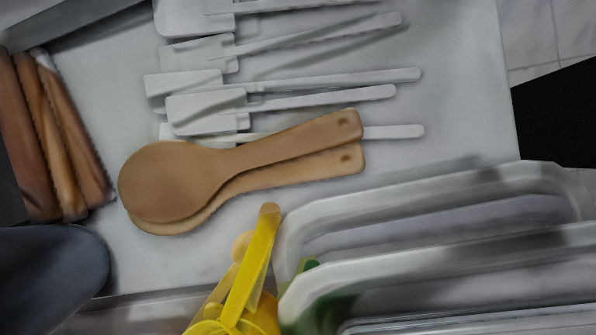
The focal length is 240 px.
Which object, the big yellow cup near <241, 281> or the wooden spoon near <167, 167>, has more distance to the camera?
the wooden spoon
Give the depth of the spatula near <206, 119> relative to the camera. (Unit: m) Round it.
0.23m, roughly.
How far does the spot at pixel <531, 309> lie from the point of view of this shot in m? Round it.
Maybe 0.16m.
Compute the depth of the spot at pixel <347, 309> in camera coordinates. (Unit: m) Round it.
0.19m from the camera.
